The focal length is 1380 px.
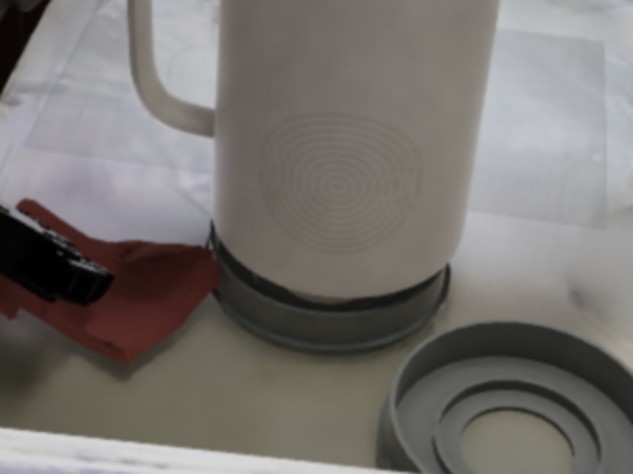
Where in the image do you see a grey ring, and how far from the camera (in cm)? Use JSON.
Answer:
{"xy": [603, 450], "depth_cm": 64.1}

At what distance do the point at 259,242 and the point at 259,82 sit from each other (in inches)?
3.48

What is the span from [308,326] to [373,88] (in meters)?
0.14

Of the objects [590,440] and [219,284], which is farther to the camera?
[219,284]

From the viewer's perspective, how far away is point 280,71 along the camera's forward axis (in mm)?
597

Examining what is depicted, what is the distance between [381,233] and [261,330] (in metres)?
0.09

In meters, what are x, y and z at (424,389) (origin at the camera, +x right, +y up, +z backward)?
(0.053, -0.074, -0.672)

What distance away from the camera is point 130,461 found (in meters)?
0.49

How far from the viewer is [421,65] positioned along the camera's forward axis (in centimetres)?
58.9

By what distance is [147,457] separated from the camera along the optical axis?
48.8cm

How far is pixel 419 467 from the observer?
0.60m

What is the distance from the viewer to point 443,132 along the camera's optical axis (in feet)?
2.04

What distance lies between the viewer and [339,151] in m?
0.61

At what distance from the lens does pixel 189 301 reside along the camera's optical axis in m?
0.69

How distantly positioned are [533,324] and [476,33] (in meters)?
0.16

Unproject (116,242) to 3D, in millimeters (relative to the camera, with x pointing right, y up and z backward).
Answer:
(-105, -3, -721)
